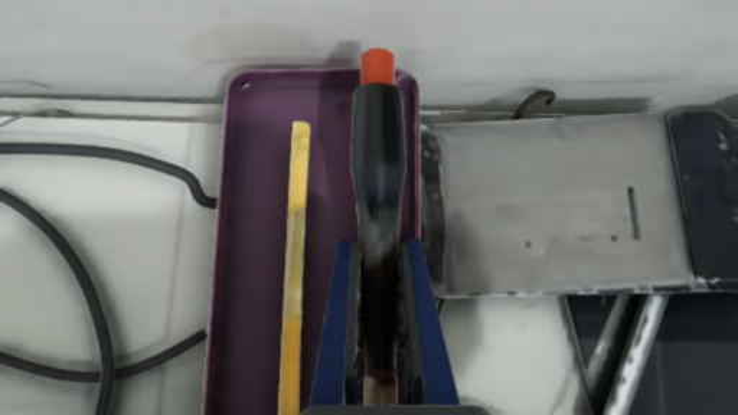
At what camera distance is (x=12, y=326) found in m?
0.202

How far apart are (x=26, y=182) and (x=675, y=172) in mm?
257

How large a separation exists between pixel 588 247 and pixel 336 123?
4.18 inches

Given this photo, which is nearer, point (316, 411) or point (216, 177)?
point (316, 411)

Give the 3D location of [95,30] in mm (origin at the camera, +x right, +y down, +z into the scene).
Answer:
(-100, -65, 190)

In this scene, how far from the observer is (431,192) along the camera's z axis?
0.665 ft

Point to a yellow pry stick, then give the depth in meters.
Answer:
(293,237), 0.188 meters

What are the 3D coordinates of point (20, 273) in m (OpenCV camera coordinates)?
(-0.138, 0.026, 0.206)

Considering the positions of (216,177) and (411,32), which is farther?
(216,177)

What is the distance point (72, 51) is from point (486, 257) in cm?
18.1

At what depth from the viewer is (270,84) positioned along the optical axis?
0.674 ft

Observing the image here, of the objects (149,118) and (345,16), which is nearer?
(345,16)

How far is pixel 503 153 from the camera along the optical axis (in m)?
0.206

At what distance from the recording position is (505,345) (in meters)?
0.203

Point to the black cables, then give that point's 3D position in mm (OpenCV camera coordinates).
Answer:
(39, 219), at (-129, 5, 204)

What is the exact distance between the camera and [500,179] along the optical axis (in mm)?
203

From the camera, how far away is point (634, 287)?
190 mm

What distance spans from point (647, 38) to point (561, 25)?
0.035 meters

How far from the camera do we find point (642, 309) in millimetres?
194

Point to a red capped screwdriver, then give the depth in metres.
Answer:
(378, 248), 0.151 metres
